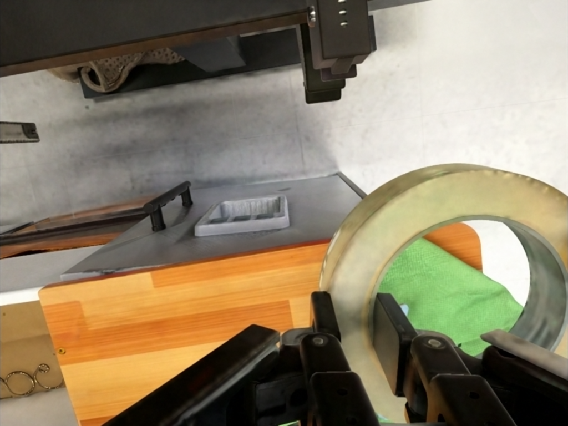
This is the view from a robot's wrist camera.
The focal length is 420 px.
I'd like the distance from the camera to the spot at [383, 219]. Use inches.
6 in
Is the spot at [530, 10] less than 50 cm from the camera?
no
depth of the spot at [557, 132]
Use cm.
90 cm
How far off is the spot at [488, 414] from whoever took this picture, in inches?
3 in
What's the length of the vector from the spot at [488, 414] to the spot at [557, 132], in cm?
101 cm
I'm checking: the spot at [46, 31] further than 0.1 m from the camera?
yes
